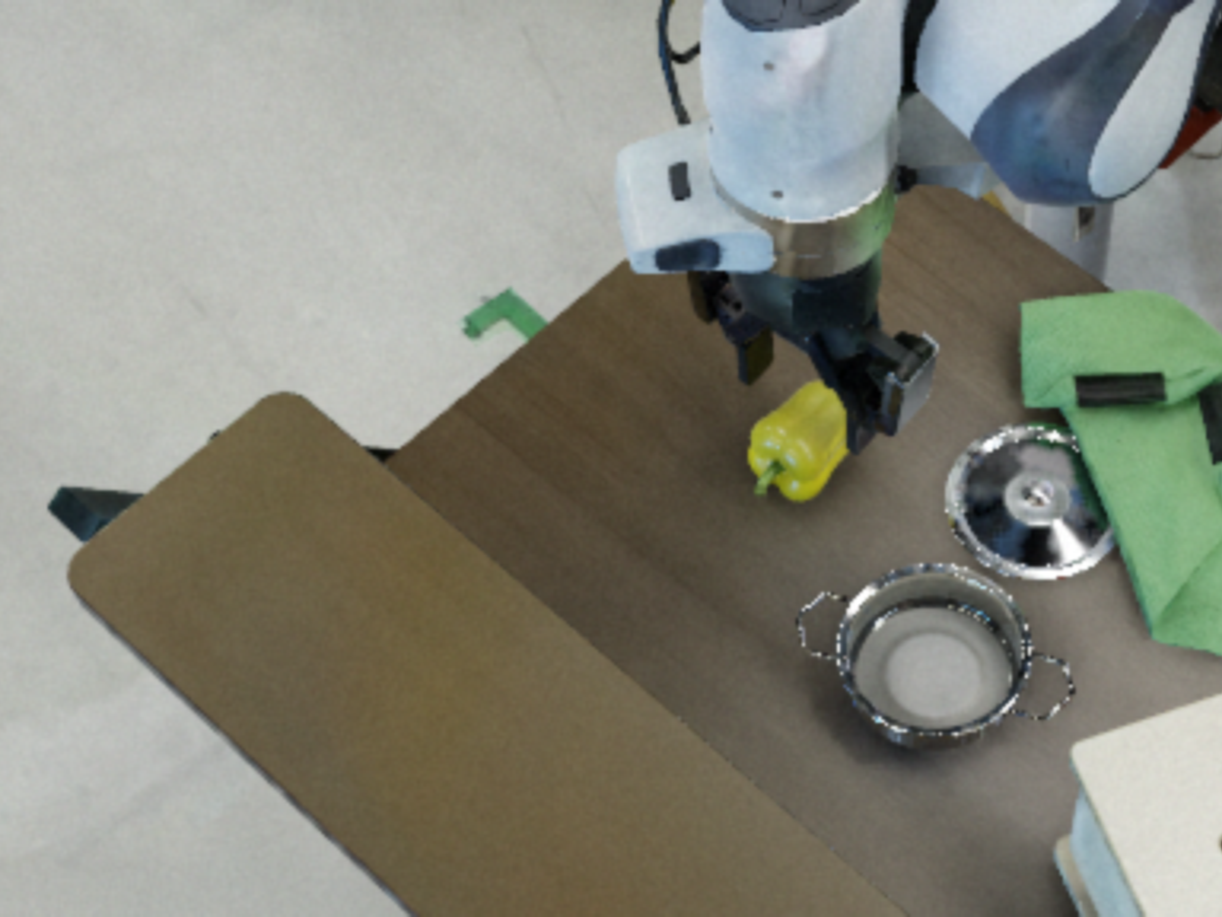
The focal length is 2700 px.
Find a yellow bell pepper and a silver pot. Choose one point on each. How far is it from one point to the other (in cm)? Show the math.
Yellow bell pepper: pixel (797, 437), depth ≈ 142.6 cm
Silver pot: pixel (962, 644), depth ≈ 140.9 cm
Difference in the image plane ≈ 13.8 cm
Depth difference = 142.6 - 140.9 = 1.7 cm
Straight-line distance = √(difference in the image plane² + depth difference²) = √(13.8² + 1.7²) = 13.9 cm
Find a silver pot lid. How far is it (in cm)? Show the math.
Pixel: (1016, 501)
Edges: (957, 535), (1091, 478)
Apparent size = √((1091 - 957)² + (535 - 478)²) = 146 px
Actual size ≈ 8.1 cm
Distance from the camera = focal length × actual size / apparent size = 2700 × 8.1 / 146 = 149.8 cm
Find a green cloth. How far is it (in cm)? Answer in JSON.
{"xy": [1194, 504], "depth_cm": 144.4}
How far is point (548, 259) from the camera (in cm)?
241.8
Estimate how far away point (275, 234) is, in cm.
244.3
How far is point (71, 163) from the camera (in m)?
2.49
